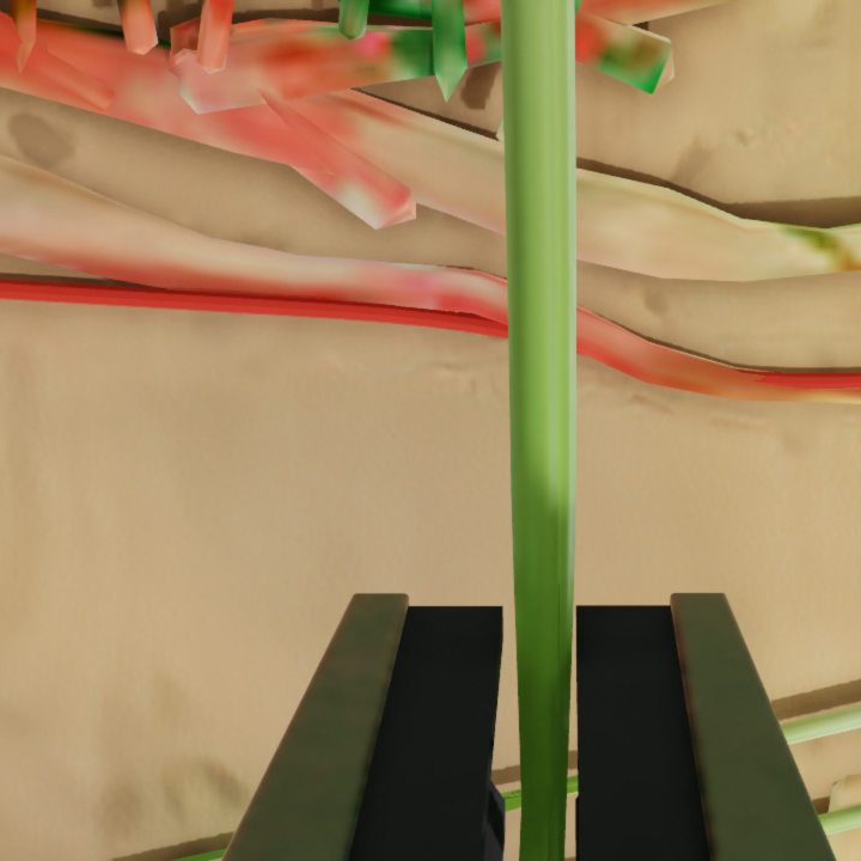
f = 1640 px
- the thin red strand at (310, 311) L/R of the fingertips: Left
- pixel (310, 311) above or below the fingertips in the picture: Above
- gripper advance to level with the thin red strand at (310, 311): 6.5 inches
